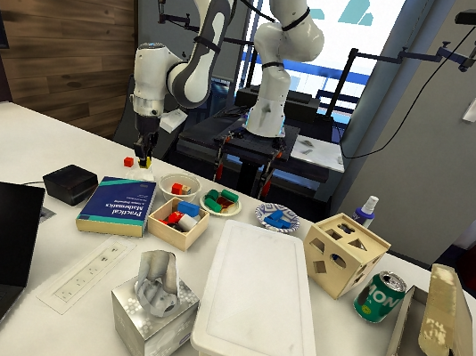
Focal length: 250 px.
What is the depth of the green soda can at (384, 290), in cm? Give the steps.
Actual size ≈ 12.7 cm
Opposite edges: (361, 316), (398, 276)
Size in pixels = sqrt((398 - 361)^2 + (316 - 276)^2) = 54 px
Distance from the camera = focal length * actual size / size in pixels = 250 * 12.7 / 54 = 58.8 cm
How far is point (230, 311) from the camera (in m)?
0.444
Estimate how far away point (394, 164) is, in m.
1.606
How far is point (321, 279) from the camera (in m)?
0.661
